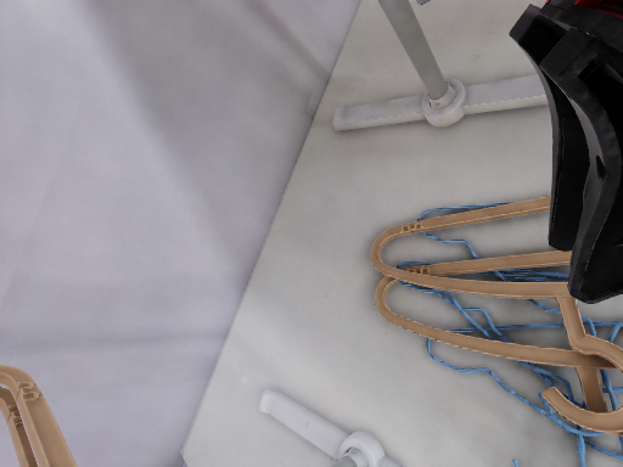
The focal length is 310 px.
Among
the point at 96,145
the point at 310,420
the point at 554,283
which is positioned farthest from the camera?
the point at 310,420

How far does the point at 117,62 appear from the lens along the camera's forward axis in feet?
1.193

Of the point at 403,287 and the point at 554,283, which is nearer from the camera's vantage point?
the point at 554,283

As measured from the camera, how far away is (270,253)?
23.88 inches

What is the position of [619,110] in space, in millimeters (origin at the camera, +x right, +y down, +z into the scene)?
(100, -40, 102)

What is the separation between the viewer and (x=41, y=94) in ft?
1.074

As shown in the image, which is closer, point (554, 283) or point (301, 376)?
point (554, 283)

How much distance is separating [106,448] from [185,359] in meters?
0.173

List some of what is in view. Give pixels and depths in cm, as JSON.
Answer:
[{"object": "beige hanger", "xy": [595, 343], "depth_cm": 27.7}, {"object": "blue hanger", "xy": [568, 428], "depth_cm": 28.3}, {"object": "clothes rack", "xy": [449, 107], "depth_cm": 42.2}]

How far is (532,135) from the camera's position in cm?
38.2

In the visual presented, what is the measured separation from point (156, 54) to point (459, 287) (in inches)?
18.13

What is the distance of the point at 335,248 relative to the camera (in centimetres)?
52.0

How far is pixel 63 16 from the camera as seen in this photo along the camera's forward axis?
1.051 ft

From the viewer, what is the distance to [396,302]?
441 millimetres

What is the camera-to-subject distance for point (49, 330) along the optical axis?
403 millimetres

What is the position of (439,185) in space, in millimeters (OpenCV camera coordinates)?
(178, -67, 437)

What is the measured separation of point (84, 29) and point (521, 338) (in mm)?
579

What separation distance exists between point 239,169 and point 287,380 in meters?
0.360
